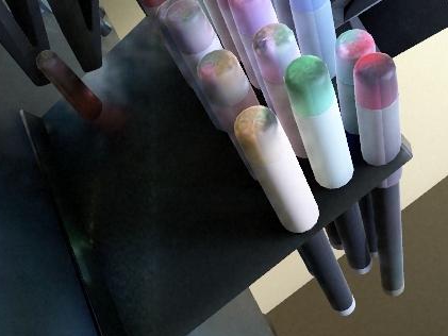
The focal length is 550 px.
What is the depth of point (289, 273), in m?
1.72
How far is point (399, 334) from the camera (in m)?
1.47
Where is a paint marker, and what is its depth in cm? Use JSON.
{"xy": [382, 97], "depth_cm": 15.3}
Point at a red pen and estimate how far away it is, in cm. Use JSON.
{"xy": [62, 83], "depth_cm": 22.7}
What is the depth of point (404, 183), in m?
1.64
